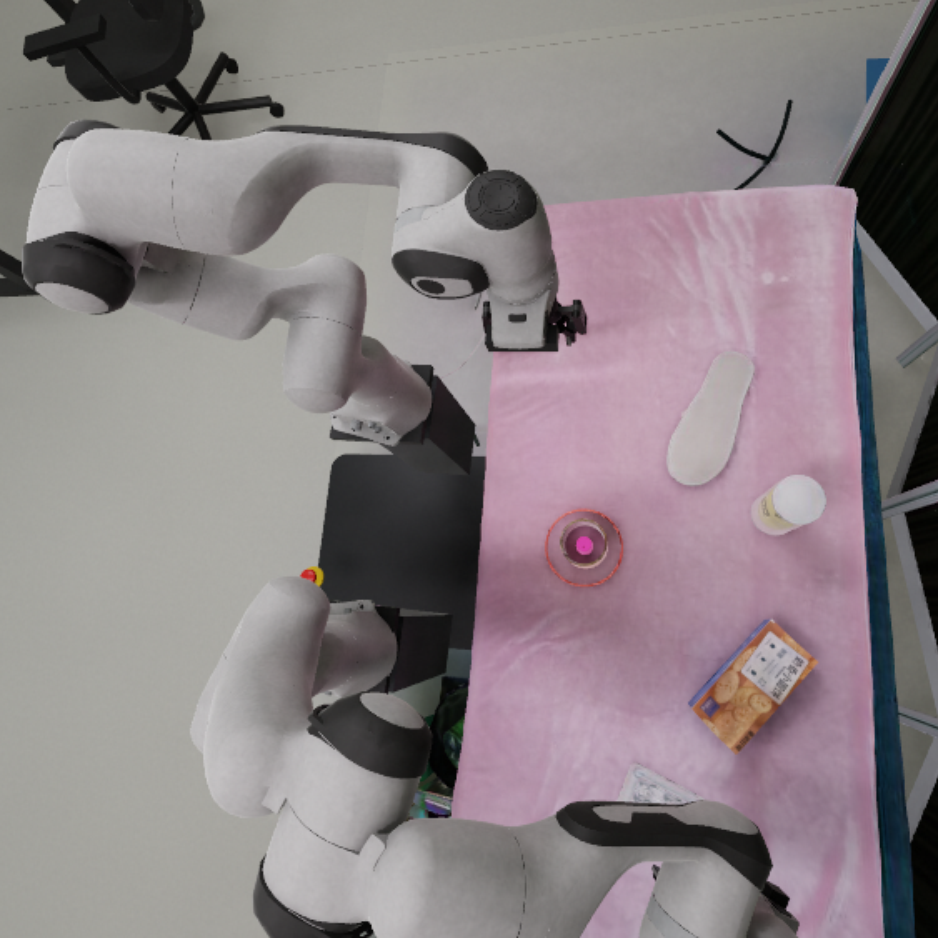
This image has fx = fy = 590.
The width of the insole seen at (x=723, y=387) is 10 cm.
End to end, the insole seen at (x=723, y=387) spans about 28 cm.
